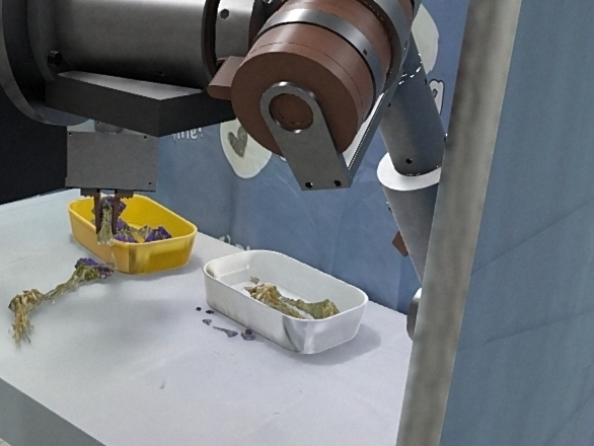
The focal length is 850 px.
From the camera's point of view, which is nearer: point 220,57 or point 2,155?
point 220,57
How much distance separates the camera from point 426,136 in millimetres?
666
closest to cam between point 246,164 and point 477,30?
point 477,30
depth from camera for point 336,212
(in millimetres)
1412
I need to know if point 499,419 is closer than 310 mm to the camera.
nope
